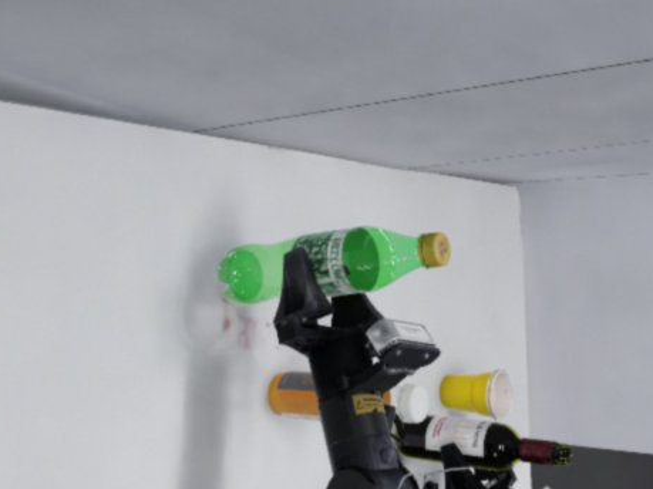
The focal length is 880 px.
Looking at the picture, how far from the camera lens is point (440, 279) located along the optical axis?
1.32 m

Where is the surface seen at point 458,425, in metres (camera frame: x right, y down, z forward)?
(0.173, 0.237, 1.151)

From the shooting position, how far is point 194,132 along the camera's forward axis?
926 millimetres

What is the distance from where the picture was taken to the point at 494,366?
1452 mm

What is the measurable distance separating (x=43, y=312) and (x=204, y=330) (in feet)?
0.64

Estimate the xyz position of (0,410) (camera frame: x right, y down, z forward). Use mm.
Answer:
(-269, 137, 739)

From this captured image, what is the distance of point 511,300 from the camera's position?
4.967ft

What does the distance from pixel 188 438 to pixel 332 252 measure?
0.26 metres

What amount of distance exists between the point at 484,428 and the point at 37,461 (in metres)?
0.58

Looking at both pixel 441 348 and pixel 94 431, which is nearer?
pixel 94 431

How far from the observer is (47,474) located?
2.532 ft

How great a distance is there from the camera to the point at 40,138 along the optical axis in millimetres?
779

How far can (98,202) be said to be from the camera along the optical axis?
82.6cm

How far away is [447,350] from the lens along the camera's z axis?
133.1 centimetres

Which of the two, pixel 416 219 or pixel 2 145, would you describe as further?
pixel 416 219

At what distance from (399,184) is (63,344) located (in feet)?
1.94

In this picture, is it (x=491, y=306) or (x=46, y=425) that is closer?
(x=46, y=425)
